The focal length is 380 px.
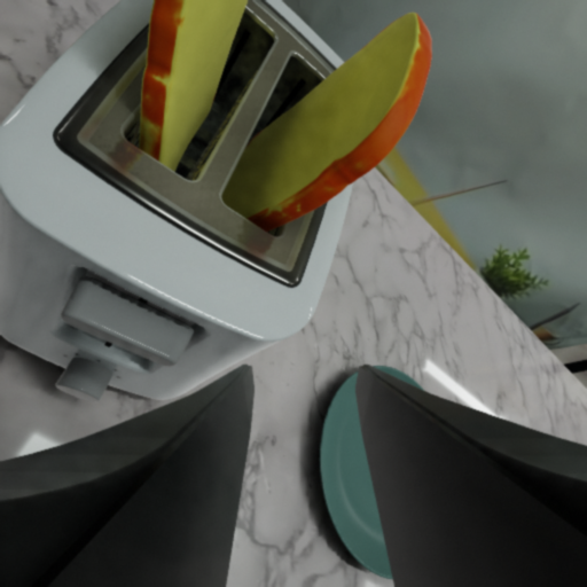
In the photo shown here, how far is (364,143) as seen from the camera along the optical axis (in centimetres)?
13.4

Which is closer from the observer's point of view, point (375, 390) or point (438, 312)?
point (375, 390)

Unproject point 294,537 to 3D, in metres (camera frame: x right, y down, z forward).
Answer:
(0.000, 0.194, 0.299)

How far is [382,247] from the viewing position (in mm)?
496

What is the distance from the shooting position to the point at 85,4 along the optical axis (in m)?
0.357

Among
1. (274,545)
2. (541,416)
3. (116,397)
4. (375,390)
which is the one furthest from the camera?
(541,416)

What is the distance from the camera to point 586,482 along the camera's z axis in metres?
0.029

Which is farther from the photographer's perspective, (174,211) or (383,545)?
(383,545)

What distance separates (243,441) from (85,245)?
80mm

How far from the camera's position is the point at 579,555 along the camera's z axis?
0.091ft

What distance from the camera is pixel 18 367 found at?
23.6 cm

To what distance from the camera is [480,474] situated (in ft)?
0.136

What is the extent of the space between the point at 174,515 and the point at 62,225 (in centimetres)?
10.5

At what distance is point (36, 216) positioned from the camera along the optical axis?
0.375 ft

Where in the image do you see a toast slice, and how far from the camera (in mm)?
(369, 112), 141 mm

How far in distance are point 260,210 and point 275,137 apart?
0.069 meters

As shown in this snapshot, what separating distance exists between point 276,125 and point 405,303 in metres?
0.318

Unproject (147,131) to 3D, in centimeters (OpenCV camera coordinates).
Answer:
(-5.8, -6.5, 15.0)
